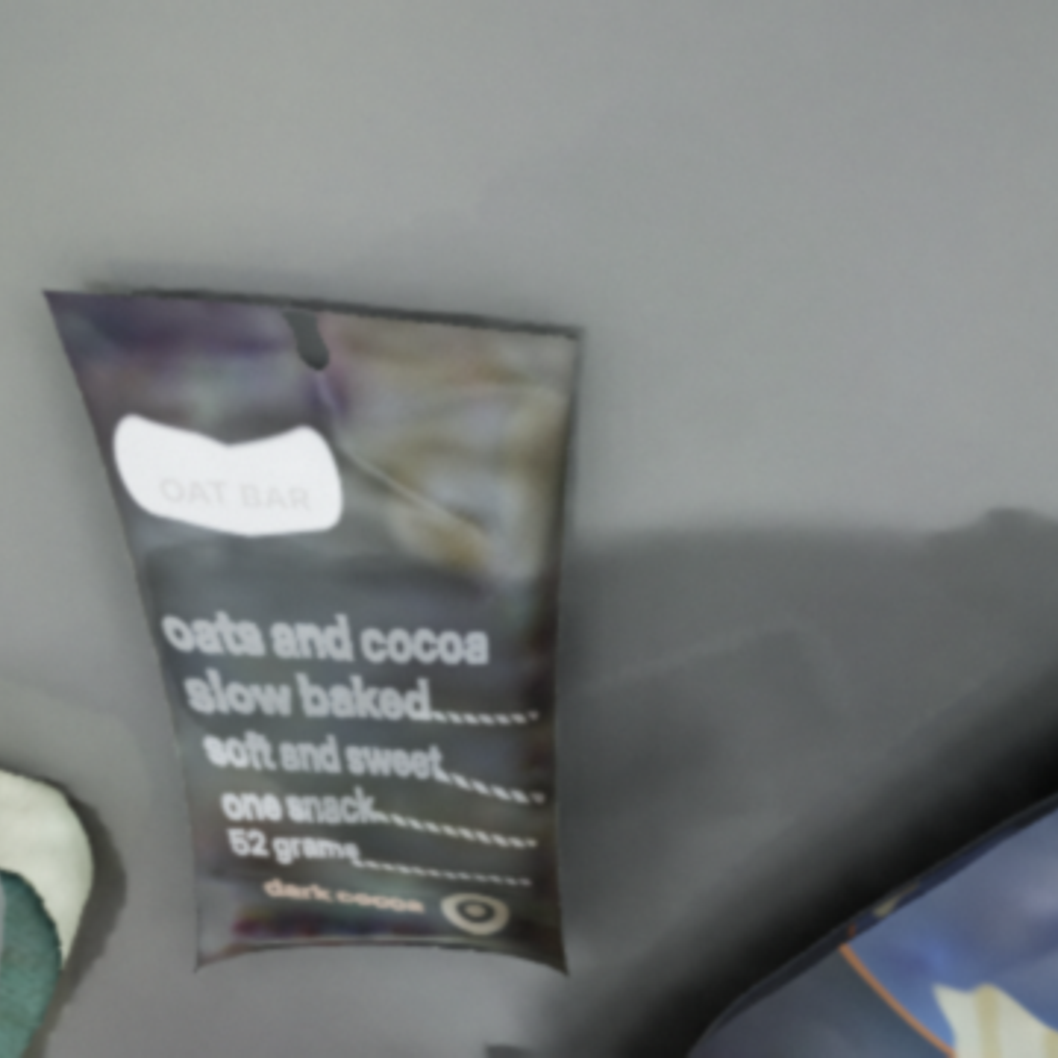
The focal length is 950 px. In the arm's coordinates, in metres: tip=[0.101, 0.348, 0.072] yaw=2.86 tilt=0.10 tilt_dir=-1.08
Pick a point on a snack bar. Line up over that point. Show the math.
Snack bar: pixel (362, 674)
Going straight down, the gripper lands at: (554, 565)
Gap right in the picture: about -0.026 m
Gap up in the picture: about -0.017 m
Picture right, in the arm's axes = (cos(yaw), sin(yaw)) = (cos(2.86), sin(2.86)) = (-0.961, 0.278)
Picture up, in the arm's axes = (-sin(yaw), cos(yaw)) = (-0.278, -0.961)
Move = gap right * picture right + gap up * picture up = -0.026 * (-0.961, 0.278) + (-0.017) * (-0.278, -0.961) = (0.030, 0.009) m
Goal = tip + move = (0.101, 0.348) + (0.030, 0.009) = (0.131, 0.357) m
Length of the move = sqrt(0.030^2 + 0.009^2) = 0.031 m
Lined up to begin with (within 0.02 m)? 0.031 >= 0.02, so no
